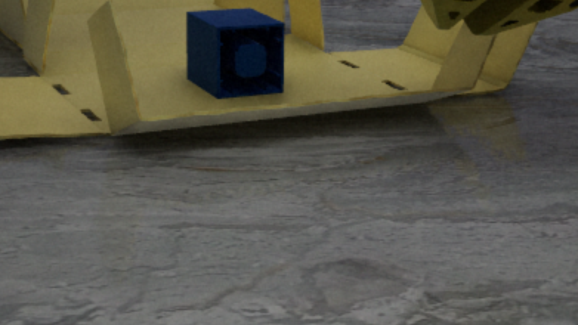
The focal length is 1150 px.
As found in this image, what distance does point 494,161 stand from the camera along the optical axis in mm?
433

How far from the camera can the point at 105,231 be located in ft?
1.182

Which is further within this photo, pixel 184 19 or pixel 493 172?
pixel 184 19

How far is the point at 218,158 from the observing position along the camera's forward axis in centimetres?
43.1

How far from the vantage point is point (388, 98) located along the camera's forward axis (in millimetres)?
465

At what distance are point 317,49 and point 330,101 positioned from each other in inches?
6.22

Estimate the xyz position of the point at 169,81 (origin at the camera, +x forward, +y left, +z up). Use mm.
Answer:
(531, 55, 37)

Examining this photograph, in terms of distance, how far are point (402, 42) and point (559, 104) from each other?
141 millimetres

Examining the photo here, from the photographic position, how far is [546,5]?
0.407 m

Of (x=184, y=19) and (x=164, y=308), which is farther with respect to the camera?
(x=184, y=19)

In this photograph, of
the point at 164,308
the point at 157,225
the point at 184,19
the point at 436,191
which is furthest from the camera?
the point at 184,19

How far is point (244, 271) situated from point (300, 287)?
0.019 m

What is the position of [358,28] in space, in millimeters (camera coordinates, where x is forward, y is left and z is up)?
(670, -41, 78)

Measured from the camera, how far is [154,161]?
427 millimetres

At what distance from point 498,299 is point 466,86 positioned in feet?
0.595

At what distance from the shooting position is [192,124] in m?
0.455

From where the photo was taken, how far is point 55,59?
0.564 metres
